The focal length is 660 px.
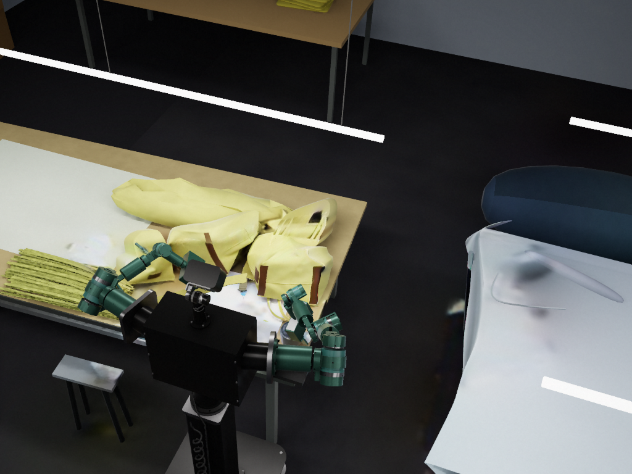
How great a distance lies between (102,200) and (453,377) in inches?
85.75

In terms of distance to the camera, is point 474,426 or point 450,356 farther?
point 450,356

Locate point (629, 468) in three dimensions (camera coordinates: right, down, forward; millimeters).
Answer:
(1186, 875, 2512)

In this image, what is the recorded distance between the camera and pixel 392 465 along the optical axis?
3.339m

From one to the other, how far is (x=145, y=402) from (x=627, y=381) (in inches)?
92.90

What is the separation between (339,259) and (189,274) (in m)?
1.416

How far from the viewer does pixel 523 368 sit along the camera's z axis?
2.825 metres

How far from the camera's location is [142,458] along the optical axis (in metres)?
3.304

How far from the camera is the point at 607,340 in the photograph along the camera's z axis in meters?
2.956

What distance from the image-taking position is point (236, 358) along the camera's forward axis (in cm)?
202.8

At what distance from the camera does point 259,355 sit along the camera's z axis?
2.089 meters

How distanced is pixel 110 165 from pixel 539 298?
244.4cm

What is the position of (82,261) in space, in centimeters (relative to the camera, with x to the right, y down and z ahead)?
(-114.1, 12.2, 324.2)

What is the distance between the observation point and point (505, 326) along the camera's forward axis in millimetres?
2985

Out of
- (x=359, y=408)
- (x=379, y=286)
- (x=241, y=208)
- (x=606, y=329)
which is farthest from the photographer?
(x=379, y=286)

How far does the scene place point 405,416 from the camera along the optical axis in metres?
3.549

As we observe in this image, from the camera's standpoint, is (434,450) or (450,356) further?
(450,356)
